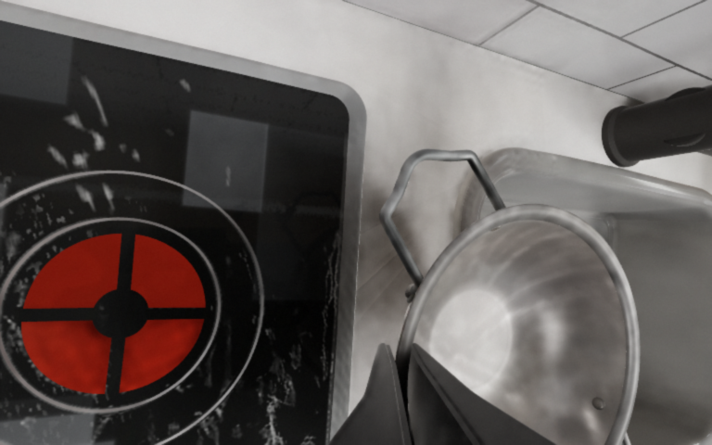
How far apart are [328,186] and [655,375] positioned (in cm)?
31.2

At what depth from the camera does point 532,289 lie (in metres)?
0.145

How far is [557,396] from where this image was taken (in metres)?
0.141

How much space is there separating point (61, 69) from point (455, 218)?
0.158 meters

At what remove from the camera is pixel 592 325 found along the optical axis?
14.0cm

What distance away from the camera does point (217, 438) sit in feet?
0.431

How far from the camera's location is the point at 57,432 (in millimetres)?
114

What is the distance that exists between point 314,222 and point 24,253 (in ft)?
0.295

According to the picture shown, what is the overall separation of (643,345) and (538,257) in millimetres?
245

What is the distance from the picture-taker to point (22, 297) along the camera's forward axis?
0.111m

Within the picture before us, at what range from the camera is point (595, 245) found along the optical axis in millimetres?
124

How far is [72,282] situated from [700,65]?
291 millimetres

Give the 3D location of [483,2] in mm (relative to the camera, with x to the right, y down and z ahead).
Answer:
(52, -90, 155)

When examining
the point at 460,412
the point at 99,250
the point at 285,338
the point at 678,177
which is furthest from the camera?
the point at 678,177

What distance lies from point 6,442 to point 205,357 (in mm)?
56

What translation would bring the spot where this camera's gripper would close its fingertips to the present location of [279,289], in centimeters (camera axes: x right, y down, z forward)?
(-4.0, -1.3, 3.2)

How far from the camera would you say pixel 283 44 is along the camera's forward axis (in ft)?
0.487

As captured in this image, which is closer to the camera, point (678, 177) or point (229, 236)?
point (229, 236)

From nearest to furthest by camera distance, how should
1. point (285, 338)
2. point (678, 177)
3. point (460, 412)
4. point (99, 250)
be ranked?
point (460, 412), point (99, 250), point (285, 338), point (678, 177)

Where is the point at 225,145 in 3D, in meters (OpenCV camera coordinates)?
(-0.047, -0.028, 0.135)

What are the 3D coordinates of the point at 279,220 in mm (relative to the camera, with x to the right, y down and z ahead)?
(-29, -1, 142)

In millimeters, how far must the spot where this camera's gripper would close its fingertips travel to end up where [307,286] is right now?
49

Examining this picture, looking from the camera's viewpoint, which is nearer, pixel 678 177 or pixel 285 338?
pixel 285 338

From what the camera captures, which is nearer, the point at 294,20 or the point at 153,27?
the point at 153,27

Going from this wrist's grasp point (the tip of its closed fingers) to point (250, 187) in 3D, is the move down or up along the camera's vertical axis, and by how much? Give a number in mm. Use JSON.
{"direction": "up", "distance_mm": 51}

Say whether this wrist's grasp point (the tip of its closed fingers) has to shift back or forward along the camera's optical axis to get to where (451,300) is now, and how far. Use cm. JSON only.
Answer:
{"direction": "forward", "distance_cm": 2.6}

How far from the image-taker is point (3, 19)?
111 millimetres
